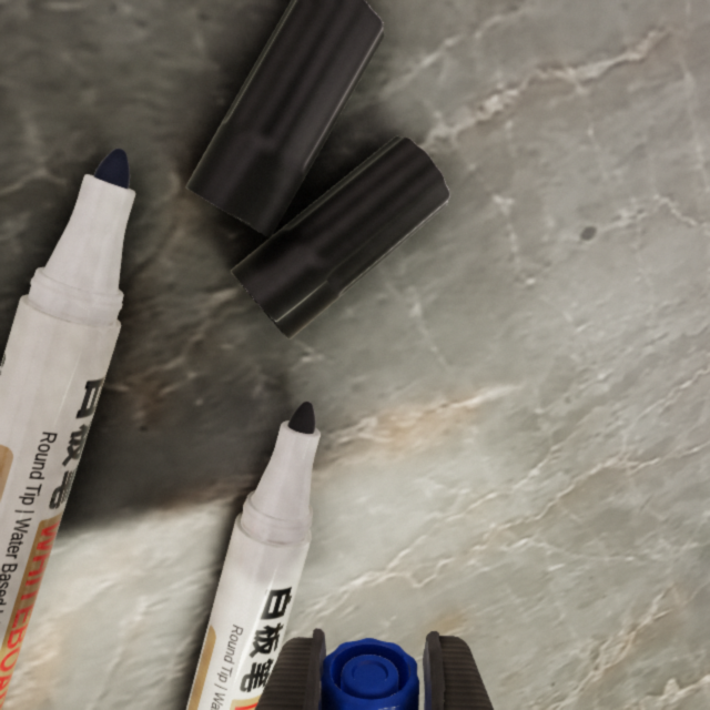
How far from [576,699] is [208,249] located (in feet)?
0.483

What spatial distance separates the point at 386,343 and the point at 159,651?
71mm

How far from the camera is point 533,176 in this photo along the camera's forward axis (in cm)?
12.0

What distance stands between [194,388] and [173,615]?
44 millimetres

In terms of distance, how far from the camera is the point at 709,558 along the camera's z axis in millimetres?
170

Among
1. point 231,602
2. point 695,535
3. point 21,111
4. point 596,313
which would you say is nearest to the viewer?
point 21,111

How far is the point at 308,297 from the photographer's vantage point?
98 mm

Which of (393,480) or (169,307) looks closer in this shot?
(169,307)

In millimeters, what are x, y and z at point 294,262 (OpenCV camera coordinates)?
(-9, -14, 96)

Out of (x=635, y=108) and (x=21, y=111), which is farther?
(x=635, y=108)

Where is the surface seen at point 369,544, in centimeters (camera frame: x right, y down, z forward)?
(0.3, 3.8, 13.2)

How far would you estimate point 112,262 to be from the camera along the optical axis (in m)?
0.091

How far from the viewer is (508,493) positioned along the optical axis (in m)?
0.140

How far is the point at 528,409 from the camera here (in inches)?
5.33

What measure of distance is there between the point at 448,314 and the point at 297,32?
0.055 metres

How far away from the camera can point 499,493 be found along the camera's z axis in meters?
0.139

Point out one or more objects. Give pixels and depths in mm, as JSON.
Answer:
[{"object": "white pen", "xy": [279, 524], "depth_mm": 109}, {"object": "black pen cap", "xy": [320, 259], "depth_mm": 97}]

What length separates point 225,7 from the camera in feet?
0.311
